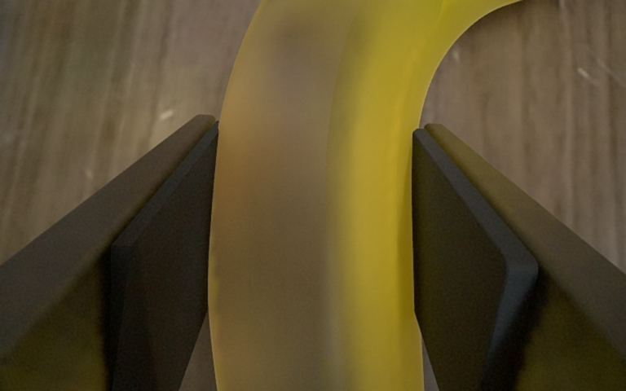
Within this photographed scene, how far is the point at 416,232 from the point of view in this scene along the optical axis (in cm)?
8.0

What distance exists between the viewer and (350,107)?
7.4cm

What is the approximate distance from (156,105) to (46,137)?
3.6cm

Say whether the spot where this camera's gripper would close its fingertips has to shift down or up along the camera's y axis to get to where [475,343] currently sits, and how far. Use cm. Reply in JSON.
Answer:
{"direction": "down", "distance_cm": 1.9}

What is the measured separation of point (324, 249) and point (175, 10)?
10.9 cm

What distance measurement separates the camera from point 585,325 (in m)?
0.036

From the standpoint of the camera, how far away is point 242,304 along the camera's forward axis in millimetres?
72

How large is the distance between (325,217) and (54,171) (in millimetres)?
104

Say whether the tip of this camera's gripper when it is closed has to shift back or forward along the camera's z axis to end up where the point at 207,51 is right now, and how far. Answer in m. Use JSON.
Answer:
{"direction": "forward", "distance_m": 0.041}

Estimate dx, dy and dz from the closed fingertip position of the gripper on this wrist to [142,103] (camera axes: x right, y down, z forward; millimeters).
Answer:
(-53, -27, 40)

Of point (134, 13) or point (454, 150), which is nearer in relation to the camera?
point (454, 150)

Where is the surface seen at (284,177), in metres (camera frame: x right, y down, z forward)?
(-0.005, -0.003, 0.072)

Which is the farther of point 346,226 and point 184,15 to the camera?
point 184,15

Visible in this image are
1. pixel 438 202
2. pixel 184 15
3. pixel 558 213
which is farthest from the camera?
pixel 184 15

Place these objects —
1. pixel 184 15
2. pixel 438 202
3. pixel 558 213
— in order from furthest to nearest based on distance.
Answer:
pixel 184 15 → pixel 558 213 → pixel 438 202

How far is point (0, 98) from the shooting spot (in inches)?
5.53

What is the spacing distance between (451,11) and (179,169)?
66 millimetres

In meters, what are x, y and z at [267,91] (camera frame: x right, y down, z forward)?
(-0.008, -0.018, 0.078)

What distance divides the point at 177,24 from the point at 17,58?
5.3 centimetres

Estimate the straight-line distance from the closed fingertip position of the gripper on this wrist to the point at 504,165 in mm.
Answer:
59

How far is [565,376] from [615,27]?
0.127 metres

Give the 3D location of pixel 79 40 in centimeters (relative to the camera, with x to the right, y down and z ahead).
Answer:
(-7.5, -5.0, 14.2)

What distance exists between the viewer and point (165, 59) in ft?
0.452

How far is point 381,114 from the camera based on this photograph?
0.078m

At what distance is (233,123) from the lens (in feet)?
0.262

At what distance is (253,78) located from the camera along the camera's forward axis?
0.080 m

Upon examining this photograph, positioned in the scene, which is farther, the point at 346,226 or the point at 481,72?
the point at 481,72
